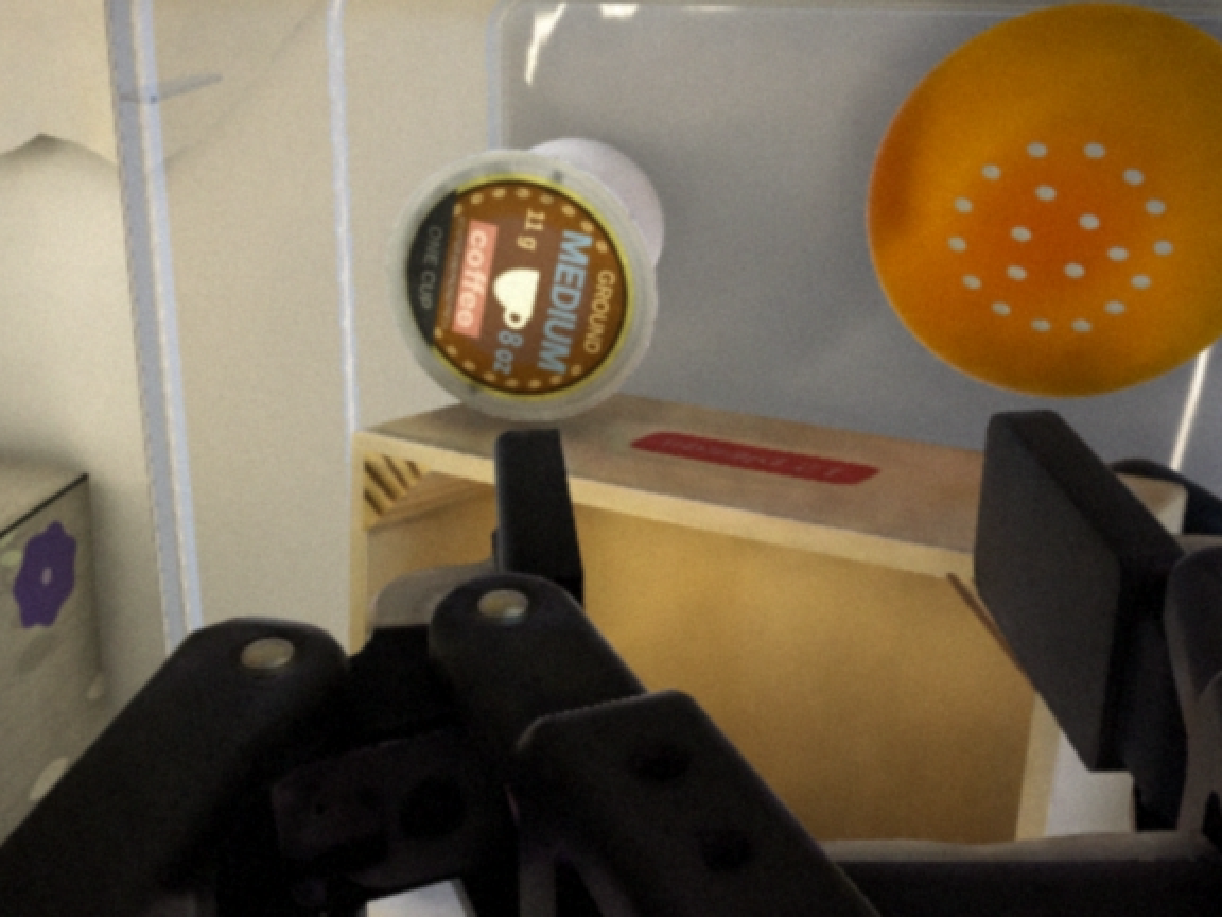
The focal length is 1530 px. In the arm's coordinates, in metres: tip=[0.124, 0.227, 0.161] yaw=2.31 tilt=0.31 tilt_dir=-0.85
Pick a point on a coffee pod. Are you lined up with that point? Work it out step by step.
Coffee pod: at (544, 245)
Where the gripper would land: (866, 176)
Gap right in the image ≈ -0.052 m
Gap up in the image ≈ -0.003 m
Image right, in the arm's axes = (cos(yaw), sin(yaw)) = (cos(2.31), sin(2.31)) = (-0.674, 0.739)
Image up, in the arm's axes = (-sin(yaw), cos(yaw)) = (-0.739, -0.674)
Move = gap right × image right + gap up × image up = -0.052 × (-0.674, 0.739) + (-0.003) × (-0.739, -0.674) = (0.037, -0.036) m
New position = tip + move = (0.124, 0.227) + (0.037, -0.036) = (0.161, 0.191) m
Length of the move = √(0.037² + (-0.036)²) = 0.052 m
Lined up (within 0.02 m)? 0.052 ≥ 0.02, so no
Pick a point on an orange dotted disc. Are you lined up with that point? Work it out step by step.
Orange dotted disc: at (1097, 253)
Where the gripper would land: (866, 176)
Gap right in the image ≈ 0.041 m
Gap up in the image ≈ -0.007 m
Image right, in the arm's axes = (cos(yaw), sin(yaw)) = (cos(2.31), sin(2.31)) = (-0.674, 0.739)
Image up, in the arm's axes = (-sin(yaw), cos(yaw)) = (-0.739, -0.674)
Move = gap right × image right + gap up × image up = 0.041 × (-0.674, 0.739) + (-0.007) × (-0.739, -0.674) = (-0.022, 0.035) m
New position = tip + move = (0.124, 0.227) + (-0.022, 0.035) = (0.102, 0.262) m
Length of the move = √((-0.022)² + 0.035²) = 0.041 m
Lined up (within 0.02 m)? 0.041 ≥ 0.02, so no
